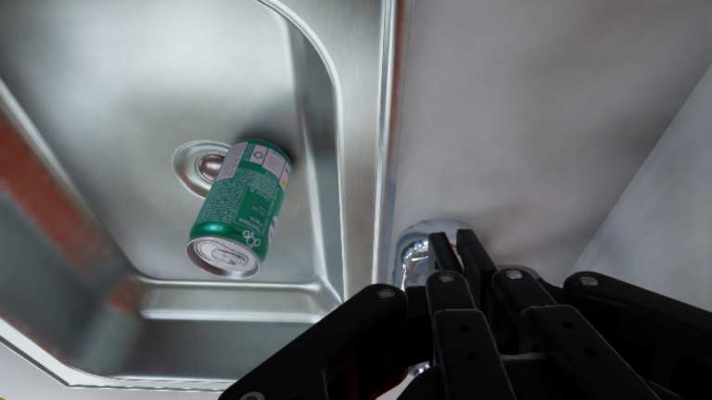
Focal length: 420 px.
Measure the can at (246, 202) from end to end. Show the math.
Actual span ≈ 11.2 cm
Edge pixels: (213, 274), (274, 145)
Span in pixels = √((274 - 213)² + (274 - 145)²) = 143 px
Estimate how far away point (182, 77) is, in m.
0.305
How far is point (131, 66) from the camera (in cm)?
30.0
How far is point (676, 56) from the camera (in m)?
0.171
